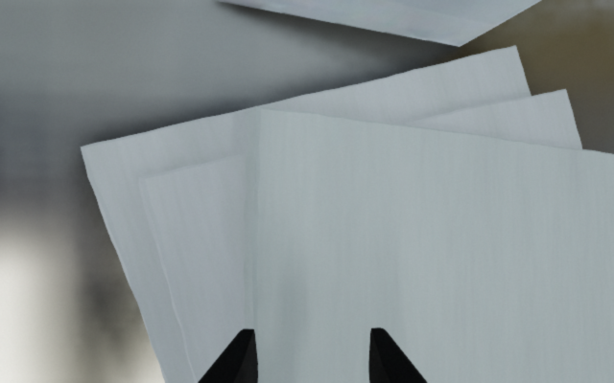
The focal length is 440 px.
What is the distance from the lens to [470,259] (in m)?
0.167

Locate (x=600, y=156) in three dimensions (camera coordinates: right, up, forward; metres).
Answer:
(0.134, 0.016, 0.202)

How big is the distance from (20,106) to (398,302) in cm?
14.4

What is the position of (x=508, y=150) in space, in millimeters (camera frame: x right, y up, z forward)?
(82, 17, 179)

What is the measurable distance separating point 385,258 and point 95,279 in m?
0.101

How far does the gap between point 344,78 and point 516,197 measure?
89 millimetres

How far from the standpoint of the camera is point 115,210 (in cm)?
13.8

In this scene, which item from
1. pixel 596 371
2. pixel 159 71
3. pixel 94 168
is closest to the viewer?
pixel 94 168

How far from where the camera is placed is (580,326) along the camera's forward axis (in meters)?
0.188

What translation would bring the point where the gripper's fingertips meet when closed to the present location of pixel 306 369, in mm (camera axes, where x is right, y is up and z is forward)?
(-2, -17, 31)

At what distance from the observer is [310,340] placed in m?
0.138

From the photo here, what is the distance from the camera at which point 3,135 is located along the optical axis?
146 mm

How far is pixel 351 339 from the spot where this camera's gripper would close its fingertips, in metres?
0.041

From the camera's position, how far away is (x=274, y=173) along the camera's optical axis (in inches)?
5.44

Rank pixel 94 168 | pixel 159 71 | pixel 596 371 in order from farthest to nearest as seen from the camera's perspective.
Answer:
pixel 596 371 → pixel 159 71 → pixel 94 168

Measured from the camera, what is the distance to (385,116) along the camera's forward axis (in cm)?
18.2

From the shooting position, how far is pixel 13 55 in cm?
14.9

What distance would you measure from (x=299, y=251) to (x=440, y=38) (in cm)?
14.2

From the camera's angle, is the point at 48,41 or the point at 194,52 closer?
the point at 48,41

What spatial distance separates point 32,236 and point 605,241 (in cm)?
23.2

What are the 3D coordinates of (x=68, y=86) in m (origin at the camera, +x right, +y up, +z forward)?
(-0.084, 0.037, 0.155)

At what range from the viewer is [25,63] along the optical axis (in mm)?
150

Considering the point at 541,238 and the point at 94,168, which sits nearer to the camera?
the point at 94,168

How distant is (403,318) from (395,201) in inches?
1.59

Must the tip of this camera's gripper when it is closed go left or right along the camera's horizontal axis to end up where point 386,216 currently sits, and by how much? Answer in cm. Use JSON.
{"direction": "right", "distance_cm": 2.6}

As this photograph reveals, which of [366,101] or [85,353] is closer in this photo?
[85,353]

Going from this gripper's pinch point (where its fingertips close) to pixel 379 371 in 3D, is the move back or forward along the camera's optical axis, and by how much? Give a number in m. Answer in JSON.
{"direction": "back", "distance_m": 0.017}
